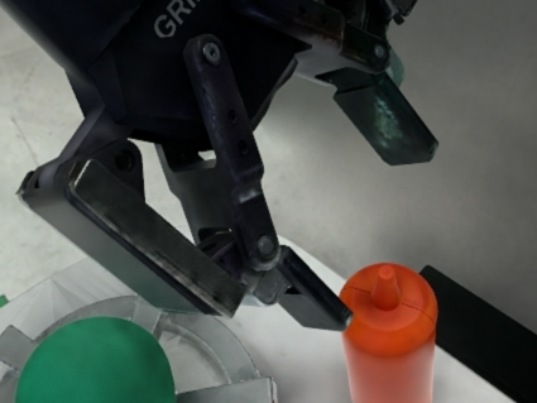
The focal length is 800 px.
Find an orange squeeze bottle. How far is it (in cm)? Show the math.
Pixel: (406, 396)
Opposite edges: (348, 383), (433, 377)
Apparent span = √((433 - 348)² + (383 - 377)²) = 85 px
Physical span ≈ 3.3 cm
Depth = focal length × physical span / apparent span = 800 × 3.3 / 85 = 31.1 cm
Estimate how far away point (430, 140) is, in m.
0.281
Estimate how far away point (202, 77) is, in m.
0.215
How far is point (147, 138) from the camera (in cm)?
22.7
